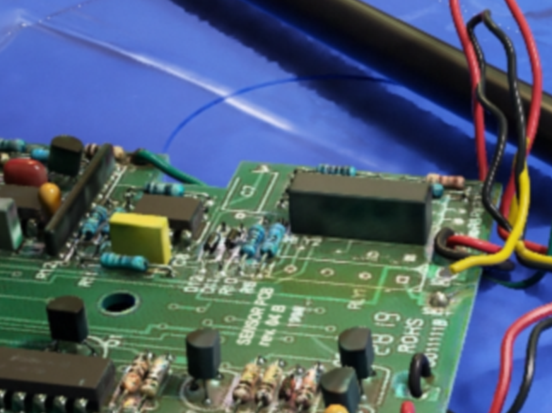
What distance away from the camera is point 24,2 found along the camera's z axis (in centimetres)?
30.5

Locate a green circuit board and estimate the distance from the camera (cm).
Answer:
(306, 313), 20.8 cm

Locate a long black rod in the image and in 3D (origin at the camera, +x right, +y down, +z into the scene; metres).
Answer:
(431, 81), at (0.024, -0.019, 0.246)

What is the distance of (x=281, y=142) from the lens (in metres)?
0.255

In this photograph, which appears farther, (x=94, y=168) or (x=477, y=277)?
(x=94, y=168)

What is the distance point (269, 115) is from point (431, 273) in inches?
2.31

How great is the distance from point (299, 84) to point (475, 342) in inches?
3.04

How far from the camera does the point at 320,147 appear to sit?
25.3 cm

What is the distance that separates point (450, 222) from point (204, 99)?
0.059 metres

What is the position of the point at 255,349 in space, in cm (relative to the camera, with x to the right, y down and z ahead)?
(-0.3, 1.8, 20.2)

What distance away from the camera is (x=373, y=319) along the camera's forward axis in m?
0.206

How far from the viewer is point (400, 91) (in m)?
0.267

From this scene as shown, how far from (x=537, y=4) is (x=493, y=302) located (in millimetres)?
96

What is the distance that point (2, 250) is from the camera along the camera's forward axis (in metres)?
0.225

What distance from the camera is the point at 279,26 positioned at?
28.8cm

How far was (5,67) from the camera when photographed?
0.920 ft

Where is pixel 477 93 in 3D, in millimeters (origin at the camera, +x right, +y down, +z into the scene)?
(29, -16, 231)
